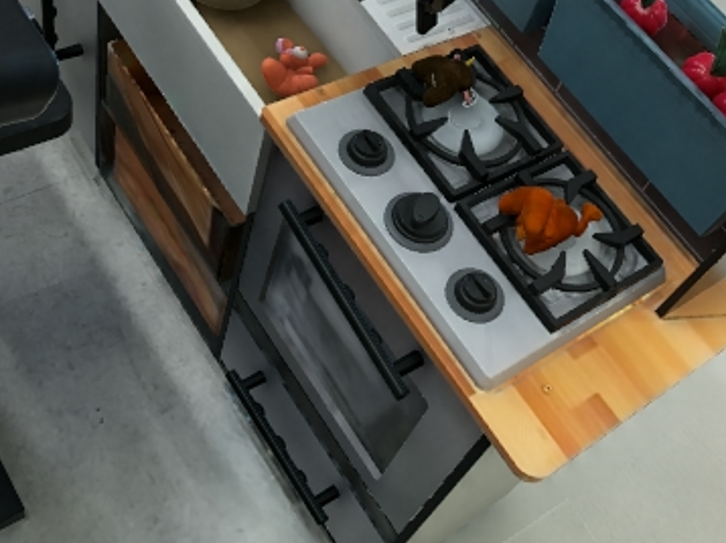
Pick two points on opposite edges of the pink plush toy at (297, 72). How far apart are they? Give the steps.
Real size ≈ 5.7 cm
Edges: (264, 58), (318, 82)
Apparent size = √((318 - 264)² + (82 - 58)²) = 59 px
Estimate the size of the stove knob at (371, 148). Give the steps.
Real size ≈ 3.4 cm
Edges: (346, 148), (386, 148)
Apparent size = 386 - 346 = 40 px
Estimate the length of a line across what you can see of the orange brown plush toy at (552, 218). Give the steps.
Real size ≈ 5.2 cm
Edges: (539, 186), (563, 241)
Apparent size = √((563 - 539)² + (241 - 186)²) = 60 px
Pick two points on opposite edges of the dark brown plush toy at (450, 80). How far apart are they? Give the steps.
Real size ≈ 5.0 cm
Edges: (419, 82), (474, 79)
Apparent size = √((474 - 419)² + (82 - 79)²) = 55 px
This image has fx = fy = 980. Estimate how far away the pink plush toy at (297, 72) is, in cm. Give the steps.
Depth = focal length × real size / apparent size = 980 × 5.7 / 59 = 94.7 cm
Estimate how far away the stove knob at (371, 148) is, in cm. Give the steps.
Depth = focal length × real size / apparent size = 980 × 3.4 / 40 = 83.3 cm
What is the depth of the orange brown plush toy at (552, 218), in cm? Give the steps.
Depth = focal length × real size / apparent size = 980 × 5.2 / 60 = 84.9 cm
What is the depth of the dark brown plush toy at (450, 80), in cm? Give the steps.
Depth = focal length × real size / apparent size = 980 × 5.0 / 55 = 89.1 cm
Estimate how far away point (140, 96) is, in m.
1.129
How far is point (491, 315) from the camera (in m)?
0.789
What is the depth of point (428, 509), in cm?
92.7
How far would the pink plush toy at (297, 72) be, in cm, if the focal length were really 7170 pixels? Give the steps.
Depth = focal length × real size / apparent size = 7170 × 5.7 / 59 = 692.7 cm
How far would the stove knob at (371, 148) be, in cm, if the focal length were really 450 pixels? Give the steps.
Depth = focal length × real size / apparent size = 450 × 3.4 / 40 = 38.2 cm
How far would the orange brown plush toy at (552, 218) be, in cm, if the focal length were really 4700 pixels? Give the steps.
Depth = focal length × real size / apparent size = 4700 × 5.2 / 60 = 407.3 cm
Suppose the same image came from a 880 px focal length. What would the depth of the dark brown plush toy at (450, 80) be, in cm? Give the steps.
Depth = focal length × real size / apparent size = 880 × 5.0 / 55 = 80.0 cm
